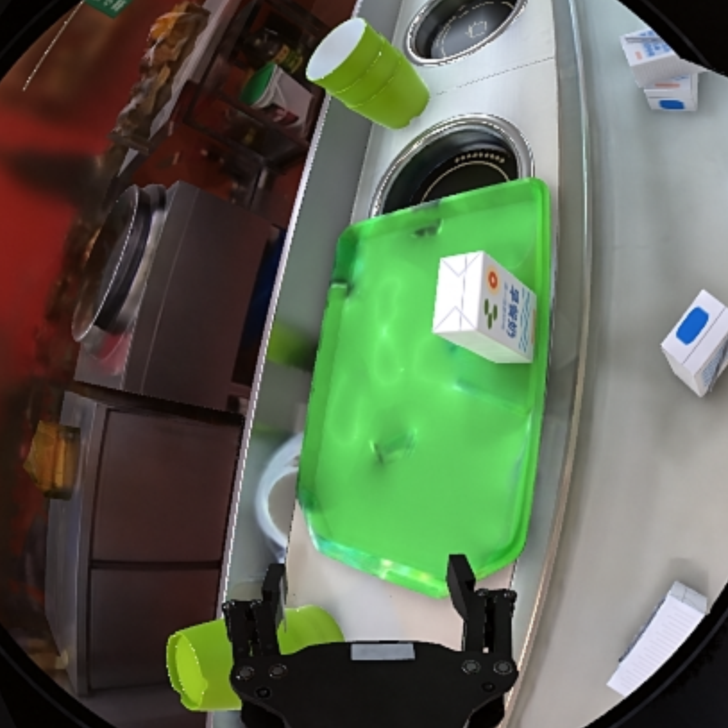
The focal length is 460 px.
Tell me the distance from the camera to the milk carton at pixel (474, 317). Round it. About 32 cm from the camera.
Pixel (235, 508) and pixel (489, 719): which is further from the camera? It would be pixel (235, 508).
From the camera, how far is pixel (337, 86)? Round it. Roughly 51 cm from the viewpoint.
Report the depth value at the black burner at pixel (476, 4). Round it. I'd say 60 cm.
the depth at pixel (457, 406)? Round it. Roughly 43 cm from the viewpoint.
